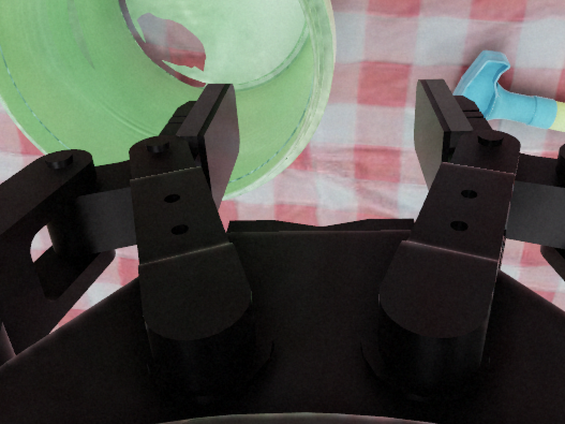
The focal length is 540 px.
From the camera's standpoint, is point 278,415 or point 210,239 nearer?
point 278,415

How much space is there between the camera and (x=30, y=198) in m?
0.10

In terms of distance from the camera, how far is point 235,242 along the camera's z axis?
8.6 cm

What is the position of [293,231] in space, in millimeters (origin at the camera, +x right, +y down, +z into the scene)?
(2, 3, 88)

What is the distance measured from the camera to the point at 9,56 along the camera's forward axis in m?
0.23

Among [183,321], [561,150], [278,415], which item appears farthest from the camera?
[561,150]

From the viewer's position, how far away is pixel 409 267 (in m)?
0.07

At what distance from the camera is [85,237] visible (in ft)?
0.37

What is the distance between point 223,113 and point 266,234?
60mm

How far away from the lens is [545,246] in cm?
11.1

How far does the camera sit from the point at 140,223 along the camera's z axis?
81 mm

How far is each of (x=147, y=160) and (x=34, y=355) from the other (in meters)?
0.05

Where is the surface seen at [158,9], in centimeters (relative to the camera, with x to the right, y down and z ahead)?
(-7.5, -12.2, 31.5)

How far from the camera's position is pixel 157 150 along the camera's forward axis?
111mm

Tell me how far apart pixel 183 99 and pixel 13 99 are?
0.11 meters

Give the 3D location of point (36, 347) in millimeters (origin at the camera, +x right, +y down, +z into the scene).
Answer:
(-30, 16, 71)

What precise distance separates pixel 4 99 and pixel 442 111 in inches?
7.43

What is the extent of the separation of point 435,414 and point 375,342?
1.0 cm

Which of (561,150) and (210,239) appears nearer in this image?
(210,239)

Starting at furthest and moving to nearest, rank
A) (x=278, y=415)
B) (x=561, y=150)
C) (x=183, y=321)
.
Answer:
(x=561, y=150) → (x=183, y=321) → (x=278, y=415)

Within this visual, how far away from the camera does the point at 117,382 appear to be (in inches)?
2.57

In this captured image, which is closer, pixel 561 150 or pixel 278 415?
pixel 278 415

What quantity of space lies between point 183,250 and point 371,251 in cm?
2.7
